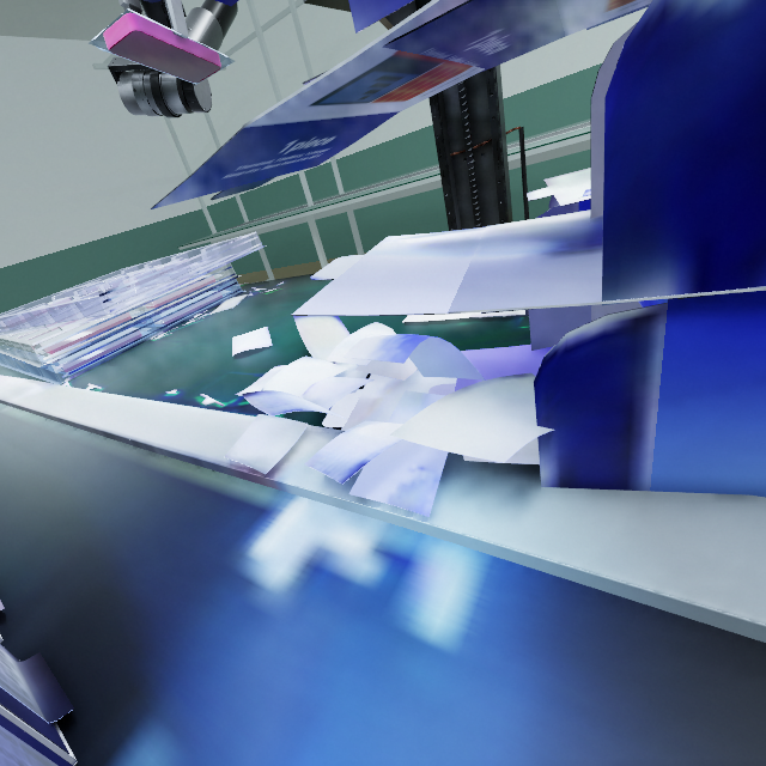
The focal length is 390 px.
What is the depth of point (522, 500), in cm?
14.6
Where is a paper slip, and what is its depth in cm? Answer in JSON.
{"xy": [336, 455], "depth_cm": 17.6}
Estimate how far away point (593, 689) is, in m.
0.099
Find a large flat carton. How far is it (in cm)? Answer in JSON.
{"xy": [362, 107], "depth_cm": 15.4}
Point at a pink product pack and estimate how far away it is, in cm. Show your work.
Pixel: (178, 60)
Opposite edges: (107, 26), (213, 74)
Size in pixels = √((213 − 107)² + (74 − 26)²) = 116 px
Real size ≈ 11.6 cm
Depth = focal length × real size ÷ size in pixels = 390 × 11.6 ÷ 116 = 39.0 cm
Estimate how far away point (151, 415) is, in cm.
31.6
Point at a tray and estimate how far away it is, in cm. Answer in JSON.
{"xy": [152, 279], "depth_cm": 52.1}
